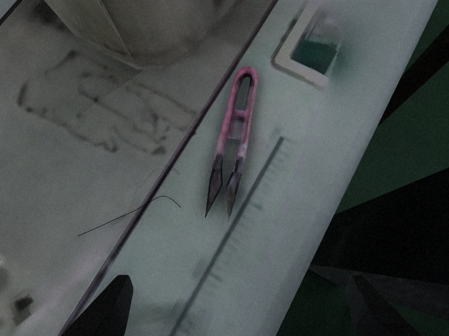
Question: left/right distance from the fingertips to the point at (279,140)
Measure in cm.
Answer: right by 2.8 cm

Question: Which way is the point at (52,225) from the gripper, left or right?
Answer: left

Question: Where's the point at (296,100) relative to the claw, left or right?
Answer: right

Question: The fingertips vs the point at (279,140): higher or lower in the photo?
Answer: lower

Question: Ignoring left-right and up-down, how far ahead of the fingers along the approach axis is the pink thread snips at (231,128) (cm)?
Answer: 10.7 cm

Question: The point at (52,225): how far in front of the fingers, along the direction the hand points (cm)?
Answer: 6.3 cm

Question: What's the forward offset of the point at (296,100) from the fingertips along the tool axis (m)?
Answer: 0.129 m

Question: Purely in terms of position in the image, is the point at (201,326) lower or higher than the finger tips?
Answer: lower

